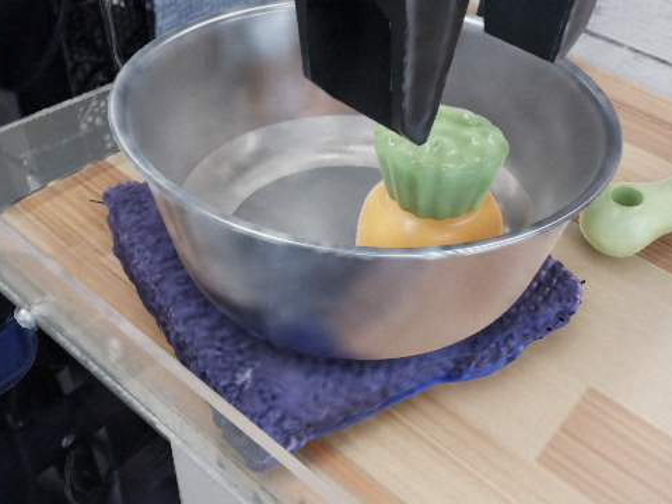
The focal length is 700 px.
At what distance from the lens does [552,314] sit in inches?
7.35

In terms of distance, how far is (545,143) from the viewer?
7.67 inches

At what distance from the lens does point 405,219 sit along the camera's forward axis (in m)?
0.166

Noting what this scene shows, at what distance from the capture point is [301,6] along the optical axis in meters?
0.118

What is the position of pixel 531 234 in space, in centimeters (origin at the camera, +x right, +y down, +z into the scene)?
(3.7, -0.3, 13.2)

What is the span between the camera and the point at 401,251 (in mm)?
126

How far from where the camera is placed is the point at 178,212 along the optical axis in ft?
0.479

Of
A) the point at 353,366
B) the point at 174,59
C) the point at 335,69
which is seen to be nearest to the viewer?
the point at 335,69

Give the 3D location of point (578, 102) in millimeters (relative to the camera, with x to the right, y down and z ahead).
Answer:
(63, -39, 181)

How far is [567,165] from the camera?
7.17 inches

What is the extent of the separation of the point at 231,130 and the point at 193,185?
2.3 centimetres

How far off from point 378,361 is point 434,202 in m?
0.040

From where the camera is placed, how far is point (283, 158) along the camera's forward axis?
0.228 metres

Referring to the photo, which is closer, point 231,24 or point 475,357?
point 475,357

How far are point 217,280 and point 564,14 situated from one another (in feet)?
0.308

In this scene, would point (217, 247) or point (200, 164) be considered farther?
point (200, 164)

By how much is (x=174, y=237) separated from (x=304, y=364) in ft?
0.139

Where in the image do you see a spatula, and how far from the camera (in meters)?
[619,224], 0.215 meters
